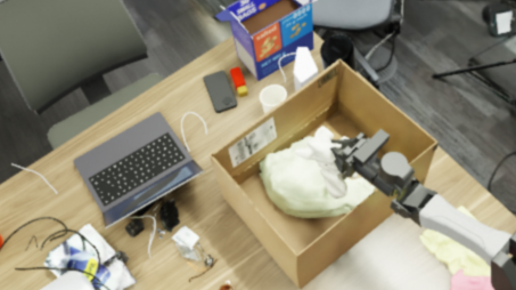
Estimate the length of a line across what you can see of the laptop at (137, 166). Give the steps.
Actual size ≈ 31.3 cm
Edge pixels: (91, 193), (181, 141)
Apparent size = sqrt((181 - 91)^2 + (193 - 141)^2) = 104 px
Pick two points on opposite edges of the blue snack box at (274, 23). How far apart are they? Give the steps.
Actual size ≈ 29.4 cm
Edge pixels: (235, 46), (316, 0)
Apparent size = sqrt((316 - 235)^2 + (46 - 0)^2) = 93 px
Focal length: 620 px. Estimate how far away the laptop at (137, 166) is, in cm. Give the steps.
Distance = focal length * actual size / apparent size = 620 * 31.3 / 104 = 186.6 cm
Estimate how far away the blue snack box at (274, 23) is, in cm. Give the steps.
Distance = focal length * actual size / apparent size = 620 * 29.4 / 93 = 196.0 cm
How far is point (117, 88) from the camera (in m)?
2.932
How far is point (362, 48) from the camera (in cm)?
288.3
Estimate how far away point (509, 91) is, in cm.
268.1
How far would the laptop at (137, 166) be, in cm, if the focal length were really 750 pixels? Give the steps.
Distance = focal length * actual size / apparent size = 750 * 31.3 / 104 = 225.7 cm
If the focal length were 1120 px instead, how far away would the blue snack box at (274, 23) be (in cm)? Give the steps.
Distance = focal length * actual size / apparent size = 1120 * 29.4 / 93 = 354.1 cm
